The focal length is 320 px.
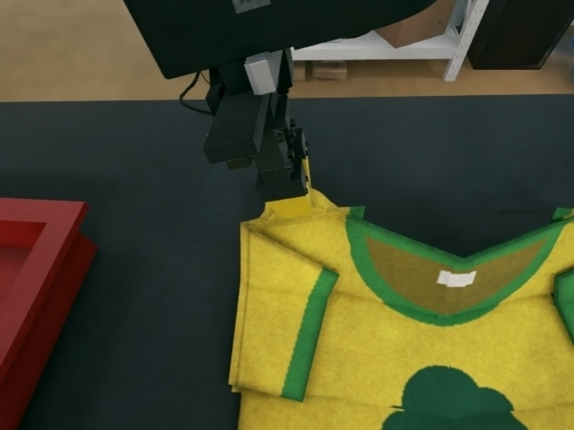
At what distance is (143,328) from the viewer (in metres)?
0.27

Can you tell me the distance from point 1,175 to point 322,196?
382mm

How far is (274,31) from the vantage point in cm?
12.0

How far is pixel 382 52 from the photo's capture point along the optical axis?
1.52m

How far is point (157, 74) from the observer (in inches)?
68.26

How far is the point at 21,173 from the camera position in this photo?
14.60 inches

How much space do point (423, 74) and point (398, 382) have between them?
1765mm

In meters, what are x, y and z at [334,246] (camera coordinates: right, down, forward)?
(0.034, 0.023, 0.238)

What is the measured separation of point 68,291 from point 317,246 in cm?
21.7

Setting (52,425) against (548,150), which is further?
(548,150)

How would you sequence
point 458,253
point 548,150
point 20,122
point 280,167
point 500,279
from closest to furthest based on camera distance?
point 280,167 < point 500,279 < point 458,253 < point 548,150 < point 20,122

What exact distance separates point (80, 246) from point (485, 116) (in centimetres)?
46.4

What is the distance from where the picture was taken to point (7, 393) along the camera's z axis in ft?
0.74

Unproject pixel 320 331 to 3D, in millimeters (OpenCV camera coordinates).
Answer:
(26, 89, 248)

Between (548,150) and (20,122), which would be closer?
(548,150)

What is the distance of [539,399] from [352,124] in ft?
1.02

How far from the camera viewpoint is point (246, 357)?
0.24 m

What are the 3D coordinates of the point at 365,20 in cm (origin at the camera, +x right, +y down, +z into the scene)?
(2.8, -7.0, 11.6)

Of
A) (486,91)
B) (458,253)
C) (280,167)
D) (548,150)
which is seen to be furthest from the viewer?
(486,91)

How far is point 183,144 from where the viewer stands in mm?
387

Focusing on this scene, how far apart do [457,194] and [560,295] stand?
0.417ft

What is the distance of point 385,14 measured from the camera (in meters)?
0.12

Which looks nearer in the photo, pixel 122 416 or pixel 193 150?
pixel 122 416
